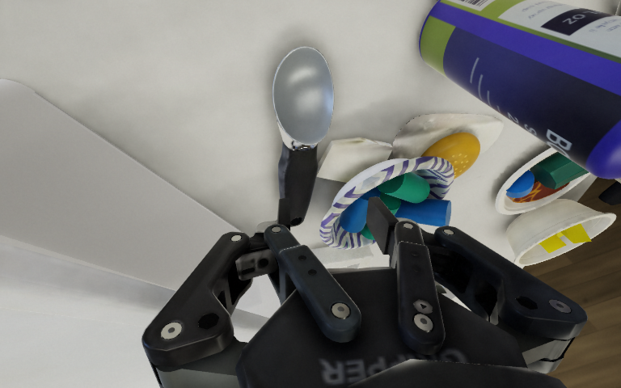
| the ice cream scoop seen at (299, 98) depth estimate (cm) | 18.5 |
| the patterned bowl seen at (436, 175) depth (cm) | 25.2 |
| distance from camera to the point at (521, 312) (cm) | 8.1 |
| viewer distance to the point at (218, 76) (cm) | 16.8 |
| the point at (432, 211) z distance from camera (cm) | 26.0 |
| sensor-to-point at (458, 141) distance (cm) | 24.9 |
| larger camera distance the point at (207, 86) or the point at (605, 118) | point at (207, 86) |
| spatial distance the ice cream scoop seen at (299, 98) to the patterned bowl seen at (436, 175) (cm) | 15.9 |
